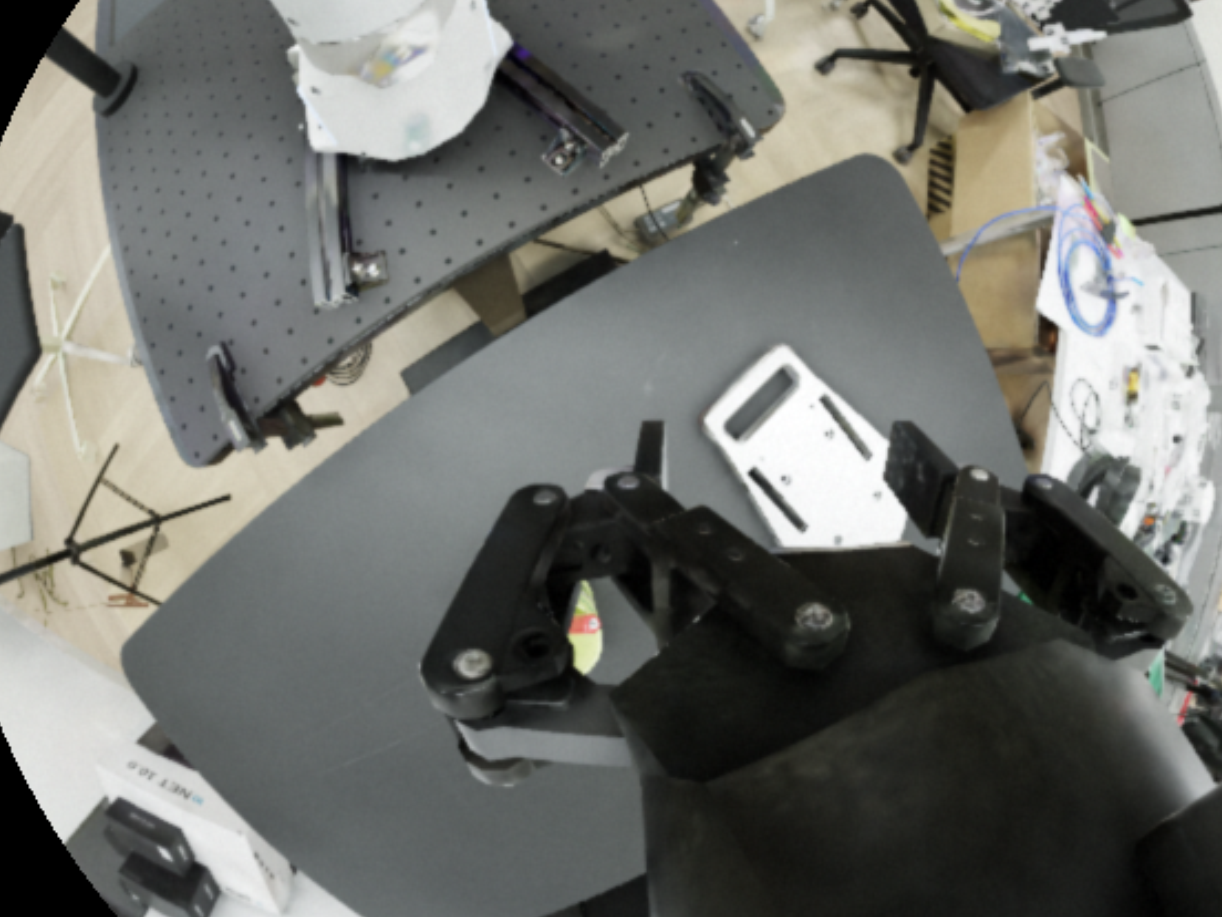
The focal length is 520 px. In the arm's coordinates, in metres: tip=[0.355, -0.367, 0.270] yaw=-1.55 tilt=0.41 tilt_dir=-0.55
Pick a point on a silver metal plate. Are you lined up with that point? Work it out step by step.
Silver metal plate: pixel (822, 481)
Going straight down, the gripper lands at: (628, 410)
Offset right in the image ≈ 0.206 m
Offset up in the image ≈ -0.081 m
Image right, in the arm's axes = (cos(yaw), sin(yaw)) = (cos(-1.55), sin(-1.55)) = (0.021, -1.000)
Image up, in the arm's axes = (-sin(yaw), cos(yaw)) = (1.000, 0.021)
Move = offset right × image right + offset up × image up = 0.206 × (0.021, -1.000) + (-0.081) × (1.000, 0.021) = (-0.077, -0.208) m
Goal = tip + move = (0.355, -0.367) + (-0.077, -0.208) = (0.278, -0.575) m
Distance to move = √((-0.077)² + (-0.208)²) = 0.222 m
Lined up (within 0.02 m)? 0.222 ≥ 0.02, so no
